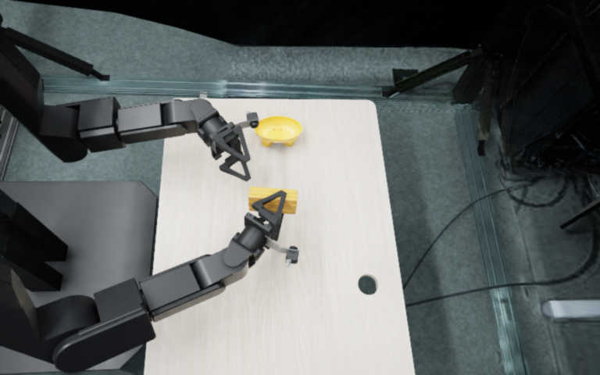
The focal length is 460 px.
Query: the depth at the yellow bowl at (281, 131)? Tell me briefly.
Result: 1.26 metres or so.
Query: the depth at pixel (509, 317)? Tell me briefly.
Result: 1.72 metres or so.
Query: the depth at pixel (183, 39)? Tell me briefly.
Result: 2.19 metres or so.
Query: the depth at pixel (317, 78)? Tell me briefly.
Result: 2.16 metres or so.
